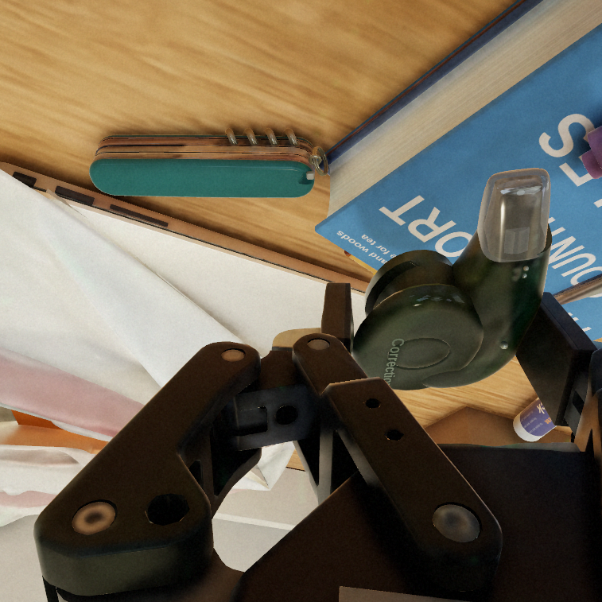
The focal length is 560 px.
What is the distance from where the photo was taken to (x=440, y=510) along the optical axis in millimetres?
73

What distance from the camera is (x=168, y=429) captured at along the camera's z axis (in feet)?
0.32

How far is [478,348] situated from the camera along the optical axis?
0.523ft

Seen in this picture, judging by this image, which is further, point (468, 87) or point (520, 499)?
point (468, 87)

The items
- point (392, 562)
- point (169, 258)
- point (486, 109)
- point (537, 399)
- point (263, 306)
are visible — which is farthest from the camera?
point (537, 399)

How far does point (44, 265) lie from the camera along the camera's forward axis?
26.2 centimetres

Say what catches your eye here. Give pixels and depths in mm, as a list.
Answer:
- green correction tape (481, 314): 144 mm
- teal pocket knife (181, 153): 213 mm

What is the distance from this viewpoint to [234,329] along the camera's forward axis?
31.0cm

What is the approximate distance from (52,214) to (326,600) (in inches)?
8.33

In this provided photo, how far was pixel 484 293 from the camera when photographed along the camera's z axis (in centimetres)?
13.7

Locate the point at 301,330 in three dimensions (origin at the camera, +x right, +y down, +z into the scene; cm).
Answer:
(0.0, 0.8, 14.3)

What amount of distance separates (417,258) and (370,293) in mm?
19

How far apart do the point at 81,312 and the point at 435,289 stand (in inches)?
7.99

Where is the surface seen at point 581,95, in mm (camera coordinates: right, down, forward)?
(80, -58, 157)

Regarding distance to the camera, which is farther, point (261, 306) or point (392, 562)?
point (261, 306)

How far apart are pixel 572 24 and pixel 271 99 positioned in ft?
0.33

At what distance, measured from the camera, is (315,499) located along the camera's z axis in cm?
55.4

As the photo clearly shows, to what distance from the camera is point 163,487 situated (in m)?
0.08
